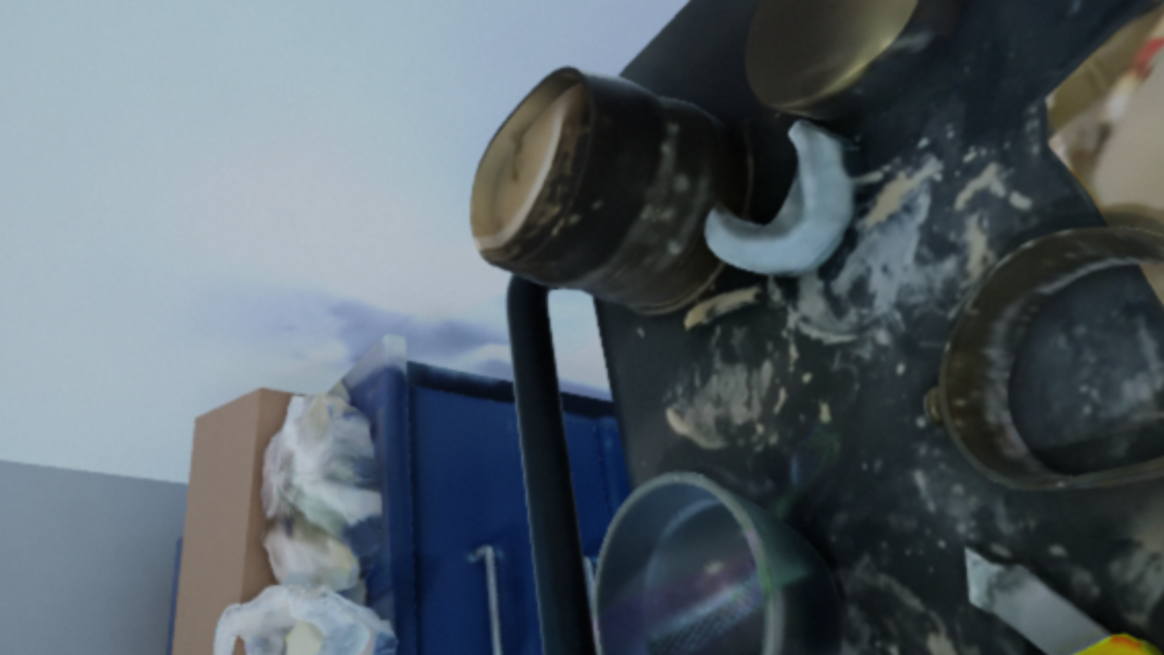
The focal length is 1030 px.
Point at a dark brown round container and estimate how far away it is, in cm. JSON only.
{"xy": [608, 183], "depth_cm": 51.5}
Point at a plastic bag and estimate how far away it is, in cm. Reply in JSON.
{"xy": [306, 493], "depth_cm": 85.0}
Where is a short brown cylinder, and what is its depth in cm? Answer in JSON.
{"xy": [894, 7], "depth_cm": 45.6}
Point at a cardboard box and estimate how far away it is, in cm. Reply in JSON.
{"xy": [230, 473], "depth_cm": 99.6}
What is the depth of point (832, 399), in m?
0.468
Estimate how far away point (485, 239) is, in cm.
59.5
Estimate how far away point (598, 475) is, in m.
0.995
